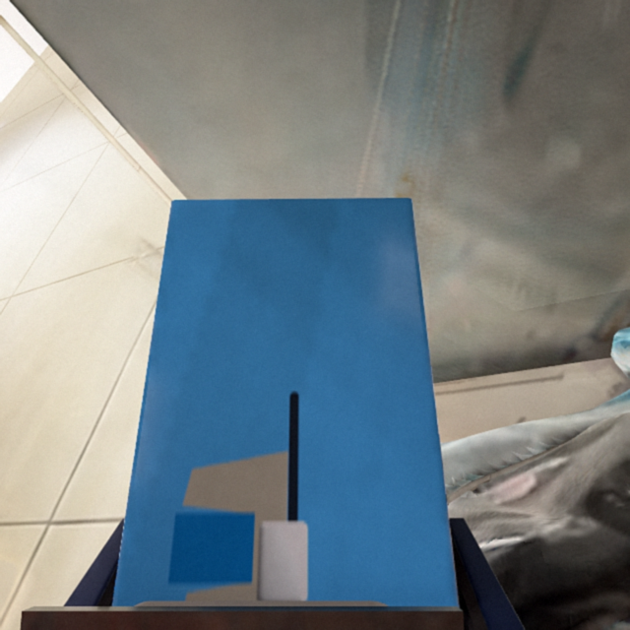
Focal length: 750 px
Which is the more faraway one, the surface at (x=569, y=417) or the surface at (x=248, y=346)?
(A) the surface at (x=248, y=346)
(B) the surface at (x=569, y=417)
(B) the surface at (x=569, y=417)
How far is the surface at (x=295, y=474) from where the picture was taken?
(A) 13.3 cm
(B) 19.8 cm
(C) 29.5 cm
(A) 13.3 cm
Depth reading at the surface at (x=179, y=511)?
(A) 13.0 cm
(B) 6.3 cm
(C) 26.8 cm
(A) 13.0 cm
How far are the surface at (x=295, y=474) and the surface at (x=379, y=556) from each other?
2.0 cm.
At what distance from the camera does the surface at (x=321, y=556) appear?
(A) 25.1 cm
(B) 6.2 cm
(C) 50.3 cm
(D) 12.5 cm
(D) 12.5 cm
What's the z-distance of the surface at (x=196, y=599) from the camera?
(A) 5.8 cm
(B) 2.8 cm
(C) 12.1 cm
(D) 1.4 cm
(C) 12.1 cm
